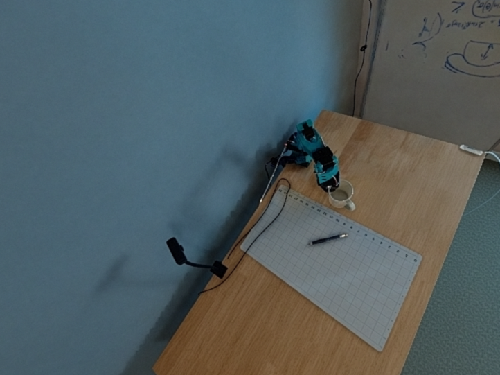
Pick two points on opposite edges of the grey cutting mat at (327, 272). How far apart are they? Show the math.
Real span ≈ 30.4 cm
Edges: (309, 300), (360, 224)
Span in pixels = √((360 − 309)² + (300 − 224)²) = 92 px
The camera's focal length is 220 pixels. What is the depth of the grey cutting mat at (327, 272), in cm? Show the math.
Depth = focal length × real span / span in pixels = 220 × 30.4 / 92 = 72.7 cm
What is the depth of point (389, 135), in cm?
87.8
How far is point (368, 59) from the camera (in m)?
1.455
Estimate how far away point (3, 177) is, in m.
0.362
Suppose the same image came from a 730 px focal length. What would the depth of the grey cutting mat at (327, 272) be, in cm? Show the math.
Depth = focal length × real span / span in pixels = 730 × 30.4 / 92 = 241.2 cm
